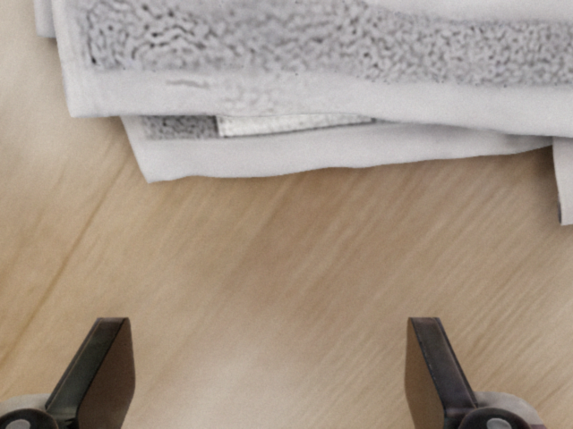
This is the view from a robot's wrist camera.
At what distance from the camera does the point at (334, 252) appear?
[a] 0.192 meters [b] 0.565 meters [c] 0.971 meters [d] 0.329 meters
a
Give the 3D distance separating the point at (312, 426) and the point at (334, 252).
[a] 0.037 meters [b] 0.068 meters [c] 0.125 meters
b
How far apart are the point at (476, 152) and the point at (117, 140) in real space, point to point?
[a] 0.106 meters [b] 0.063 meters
a
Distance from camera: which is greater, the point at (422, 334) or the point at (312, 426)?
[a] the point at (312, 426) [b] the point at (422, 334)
a
